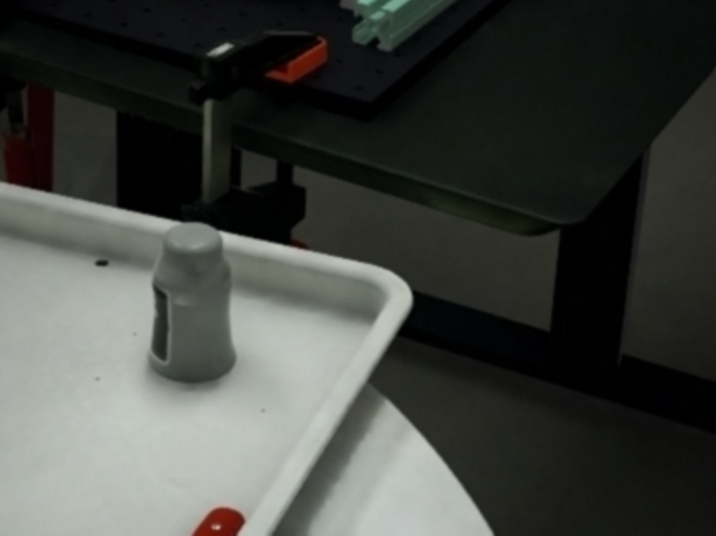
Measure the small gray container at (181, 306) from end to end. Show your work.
Physical span ≈ 7.8 cm
Edges: (191, 222), (191, 382)
Span in the image = 382 − 222 = 160 px
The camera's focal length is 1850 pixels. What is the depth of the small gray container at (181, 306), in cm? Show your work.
Depth = focal length × physical span / span in the image = 1850 × 7.8 / 160 = 90.2 cm
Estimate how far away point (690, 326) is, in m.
2.270
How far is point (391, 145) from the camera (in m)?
0.993
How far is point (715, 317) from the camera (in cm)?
228.7
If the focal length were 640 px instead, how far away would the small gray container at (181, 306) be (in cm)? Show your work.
Depth = focal length × physical span / span in the image = 640 × 7.8 / 160 = 31.2 cm
